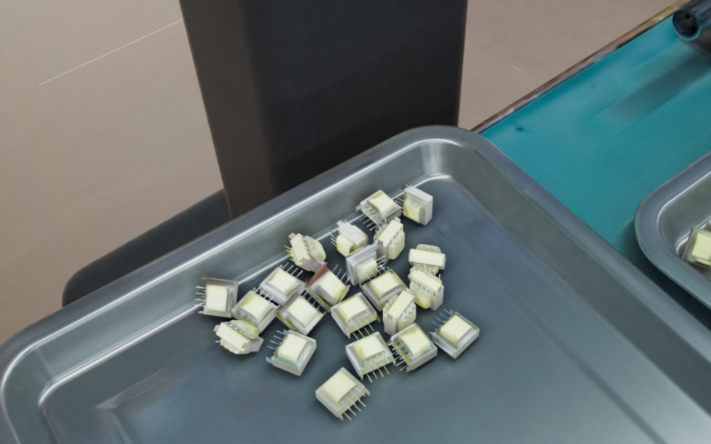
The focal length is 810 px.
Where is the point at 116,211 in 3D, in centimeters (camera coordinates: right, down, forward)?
(-41.9, -1.8, 142.3)

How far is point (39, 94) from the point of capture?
5.362ft

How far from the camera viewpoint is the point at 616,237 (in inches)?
16.92

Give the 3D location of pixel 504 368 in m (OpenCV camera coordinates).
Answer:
(0.070, 0.069, 0.379)

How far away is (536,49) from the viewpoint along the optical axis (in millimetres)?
1667

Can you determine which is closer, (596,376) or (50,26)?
(596,376)

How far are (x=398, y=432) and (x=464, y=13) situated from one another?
0.33 m

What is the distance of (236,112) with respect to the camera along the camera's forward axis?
0.57 meters

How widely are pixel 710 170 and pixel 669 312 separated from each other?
99 mm

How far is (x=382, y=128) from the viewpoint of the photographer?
59.0 centimetres

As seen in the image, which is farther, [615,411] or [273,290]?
[273,290]

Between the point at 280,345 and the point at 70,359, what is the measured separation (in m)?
0.10

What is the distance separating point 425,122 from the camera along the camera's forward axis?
2.041 feet

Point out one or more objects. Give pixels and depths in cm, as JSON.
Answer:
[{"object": "yellow transformer", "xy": [288, 360], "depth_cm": 37.4}]

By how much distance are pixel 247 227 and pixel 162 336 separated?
6.9 cm

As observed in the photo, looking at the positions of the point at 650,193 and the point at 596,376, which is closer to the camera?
the point at 596,376

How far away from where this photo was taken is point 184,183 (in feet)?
4.79

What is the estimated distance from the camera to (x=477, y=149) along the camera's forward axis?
1.465 feet
